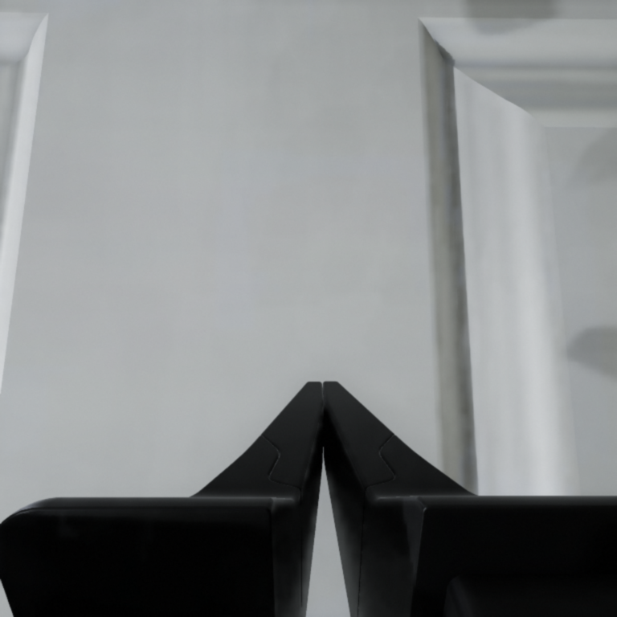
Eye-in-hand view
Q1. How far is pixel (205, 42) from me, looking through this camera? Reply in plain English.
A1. Pixel (205, 42) sits about 0.192 m away.

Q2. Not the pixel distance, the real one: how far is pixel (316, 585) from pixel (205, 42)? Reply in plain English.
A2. It comes to 0.237 m.

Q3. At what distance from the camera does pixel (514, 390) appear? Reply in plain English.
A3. I'd estimate 0.172 m.

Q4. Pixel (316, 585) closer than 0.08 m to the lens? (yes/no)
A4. no

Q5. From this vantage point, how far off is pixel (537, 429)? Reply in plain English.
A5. Approximately 0.168 m.

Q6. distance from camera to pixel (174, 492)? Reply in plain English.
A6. Roughly 0.159 m from the viewpoint.

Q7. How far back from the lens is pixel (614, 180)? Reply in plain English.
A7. It's 0.184 m away.

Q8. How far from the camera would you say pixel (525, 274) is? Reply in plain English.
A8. Its depth is about 0.178 m.

